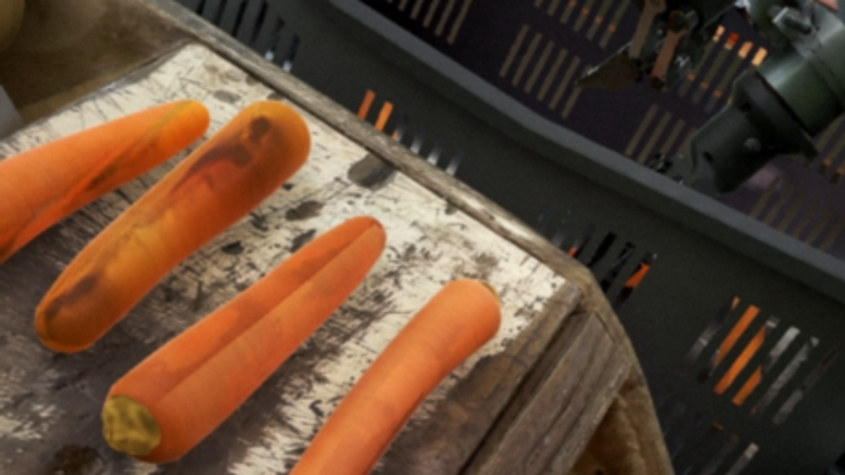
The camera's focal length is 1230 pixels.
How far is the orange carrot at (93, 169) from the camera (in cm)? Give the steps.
Actual size ≈ 3.0 cm
Opposite edges: (71, 133), (108, 192)
Apparent size = √((108 - 71)² + (192 - 133)²) = 70 px
Distance from the camera = focal length · actual size / apparent size = 1230 · 3.0 / 70 = 52.7 cm
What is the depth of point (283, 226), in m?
0.605
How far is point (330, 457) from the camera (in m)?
0.477
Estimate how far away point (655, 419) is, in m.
0.720
